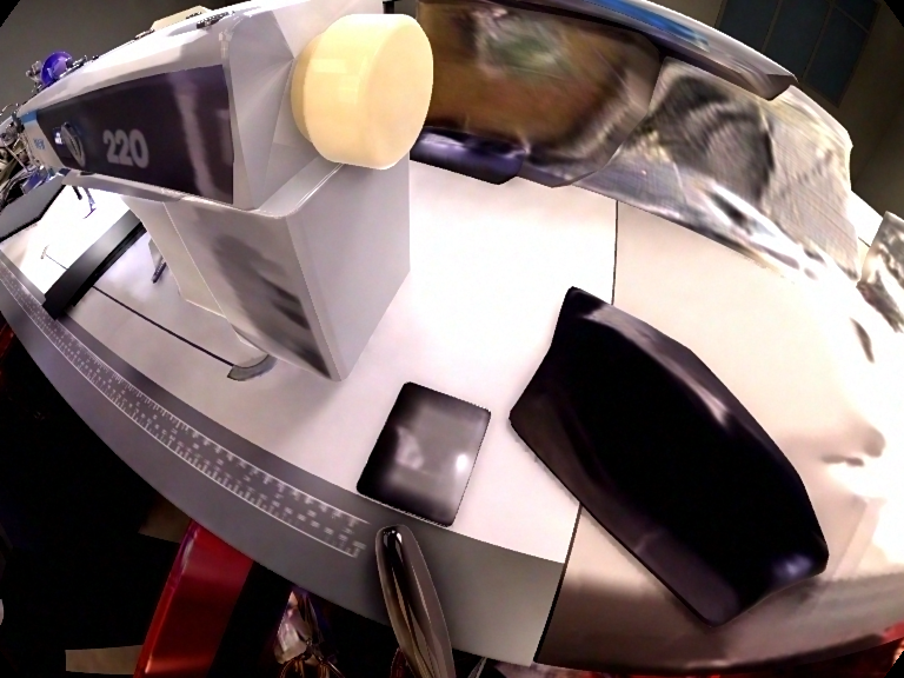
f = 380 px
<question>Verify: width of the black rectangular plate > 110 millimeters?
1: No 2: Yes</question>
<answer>1: No</answer>
